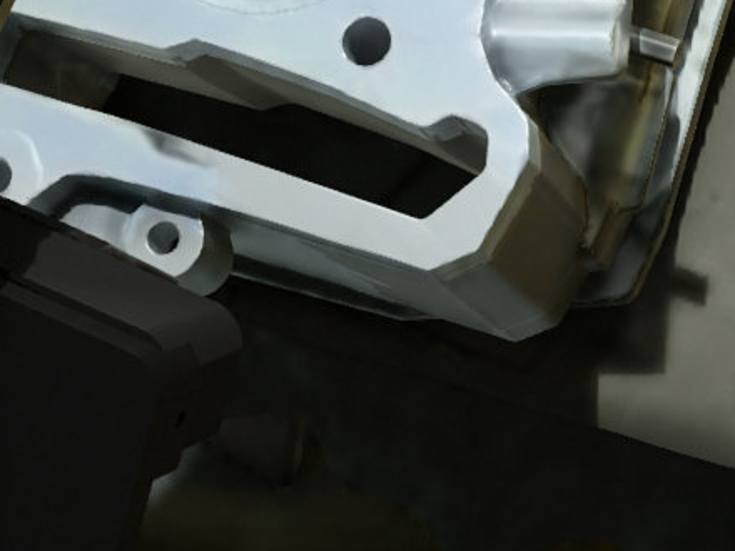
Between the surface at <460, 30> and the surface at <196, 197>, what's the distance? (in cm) About 5.5 cm.
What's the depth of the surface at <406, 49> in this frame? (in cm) About 49.5 cm.
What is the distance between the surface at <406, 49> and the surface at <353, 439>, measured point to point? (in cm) About 16.7 cm.
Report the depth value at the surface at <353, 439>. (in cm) About 64.3 cm.
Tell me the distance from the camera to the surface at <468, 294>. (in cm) About 50.8 cm.
